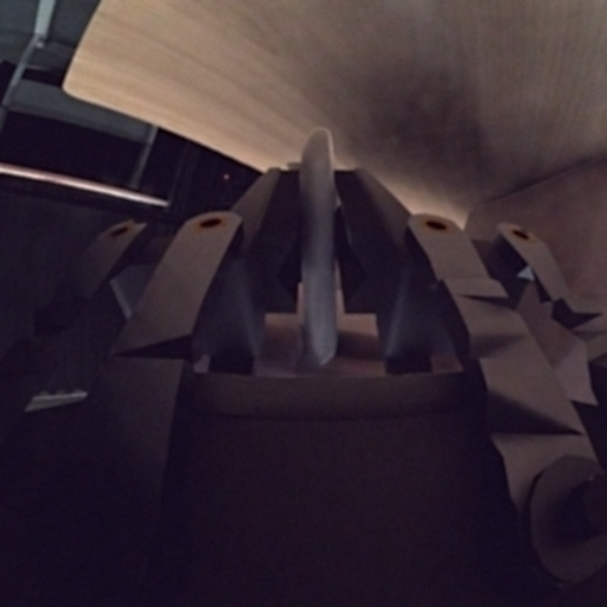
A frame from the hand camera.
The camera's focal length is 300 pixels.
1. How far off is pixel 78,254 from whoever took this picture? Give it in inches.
56.7 inches
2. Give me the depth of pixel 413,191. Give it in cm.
25.3 centimetres
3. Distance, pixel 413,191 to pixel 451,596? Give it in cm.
28.8 centimetres
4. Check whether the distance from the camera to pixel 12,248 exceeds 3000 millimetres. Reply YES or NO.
NO
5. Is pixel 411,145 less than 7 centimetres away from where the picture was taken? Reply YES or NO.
NO
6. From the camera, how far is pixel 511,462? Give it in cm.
1.6 centimetres
